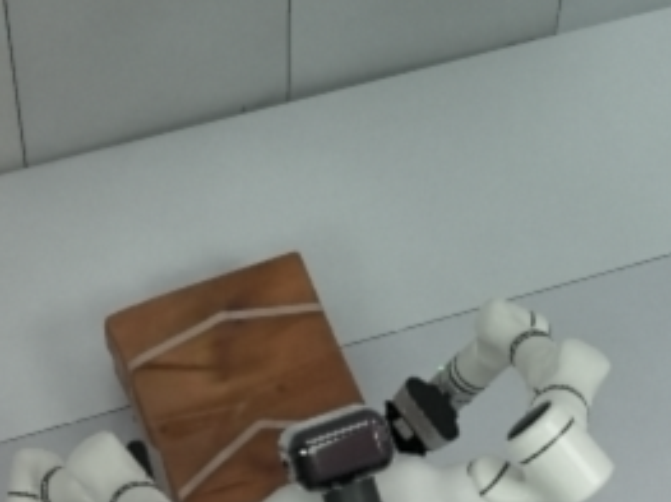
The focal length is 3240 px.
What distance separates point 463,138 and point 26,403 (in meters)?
0.755

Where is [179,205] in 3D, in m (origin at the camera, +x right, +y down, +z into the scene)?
(-0.223, -0.066, 4.665)

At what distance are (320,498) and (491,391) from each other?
0.873 metres

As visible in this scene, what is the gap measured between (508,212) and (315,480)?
1164 millimetres

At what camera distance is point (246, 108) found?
15.529 feet

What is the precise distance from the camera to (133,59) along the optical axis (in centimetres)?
453.6

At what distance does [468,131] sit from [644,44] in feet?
1.010

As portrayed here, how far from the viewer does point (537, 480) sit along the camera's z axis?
3655mm

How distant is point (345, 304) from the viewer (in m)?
4.588

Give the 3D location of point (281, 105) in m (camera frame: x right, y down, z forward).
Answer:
(-0.078, -0.213, 4.752)

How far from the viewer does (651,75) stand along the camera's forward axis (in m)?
4.790

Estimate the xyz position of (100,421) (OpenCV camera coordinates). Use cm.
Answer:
(-32.4, 23.6, 448.9)

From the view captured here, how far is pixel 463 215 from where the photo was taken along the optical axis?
15.304 feet

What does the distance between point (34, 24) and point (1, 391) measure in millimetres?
518

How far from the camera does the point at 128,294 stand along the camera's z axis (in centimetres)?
459.0

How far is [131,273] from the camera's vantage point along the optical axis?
4607mm

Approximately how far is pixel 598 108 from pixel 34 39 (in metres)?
0.868

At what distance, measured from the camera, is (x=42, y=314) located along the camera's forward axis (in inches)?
179.99
